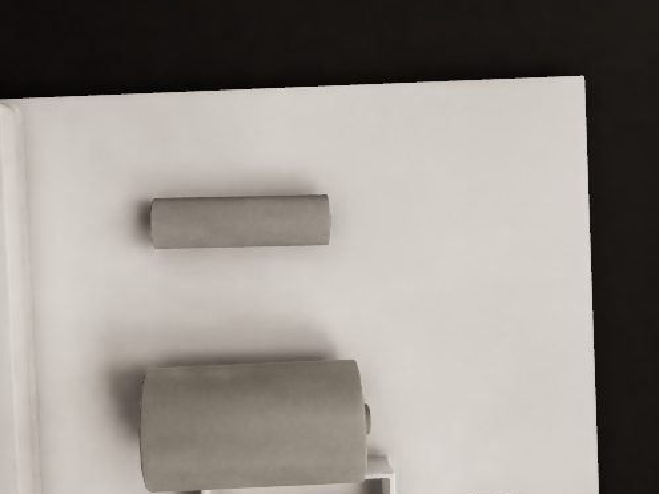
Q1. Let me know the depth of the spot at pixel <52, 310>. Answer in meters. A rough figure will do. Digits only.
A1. 0.22

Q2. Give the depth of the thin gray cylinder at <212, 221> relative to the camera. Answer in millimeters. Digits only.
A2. 205

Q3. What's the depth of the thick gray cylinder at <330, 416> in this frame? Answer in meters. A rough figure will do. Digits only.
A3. 0.19

